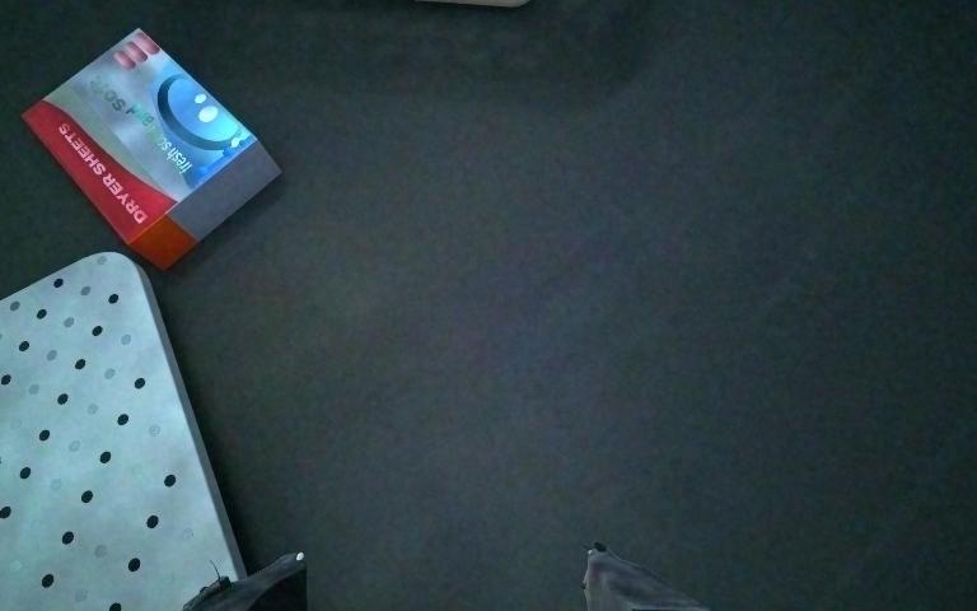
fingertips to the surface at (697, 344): 18 cm
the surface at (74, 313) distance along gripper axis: 17 cm
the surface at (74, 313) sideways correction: 18 cm left
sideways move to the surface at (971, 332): 20 cm right
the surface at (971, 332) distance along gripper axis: 14 cm
